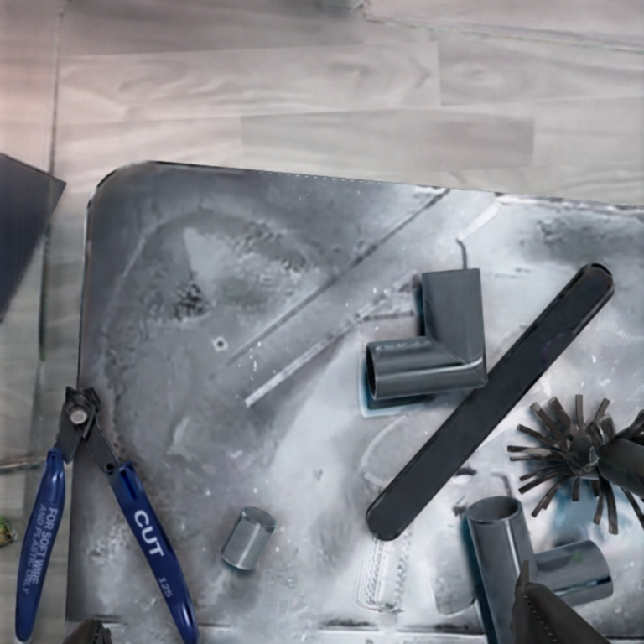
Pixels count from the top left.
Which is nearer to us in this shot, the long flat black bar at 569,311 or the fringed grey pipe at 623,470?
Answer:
The fringed grey pipe
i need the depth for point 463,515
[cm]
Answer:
30.1cm
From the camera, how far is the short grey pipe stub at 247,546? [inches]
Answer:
10.8in
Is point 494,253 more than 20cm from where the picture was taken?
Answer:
Yep
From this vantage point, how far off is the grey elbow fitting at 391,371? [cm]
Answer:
26.5cm
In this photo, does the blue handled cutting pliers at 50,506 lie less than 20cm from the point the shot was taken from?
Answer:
Nope
